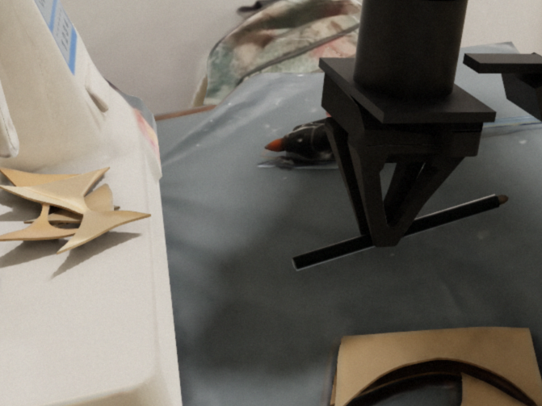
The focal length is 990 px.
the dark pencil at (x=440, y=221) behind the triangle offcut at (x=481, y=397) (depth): 12 cm
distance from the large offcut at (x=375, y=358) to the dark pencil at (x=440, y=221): 12 cm
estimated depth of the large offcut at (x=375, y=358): 52 cm
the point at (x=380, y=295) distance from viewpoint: 59 cm
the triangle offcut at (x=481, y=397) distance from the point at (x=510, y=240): 16 cm
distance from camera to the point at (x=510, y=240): 62 cm
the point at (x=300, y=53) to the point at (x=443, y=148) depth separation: 93 cm
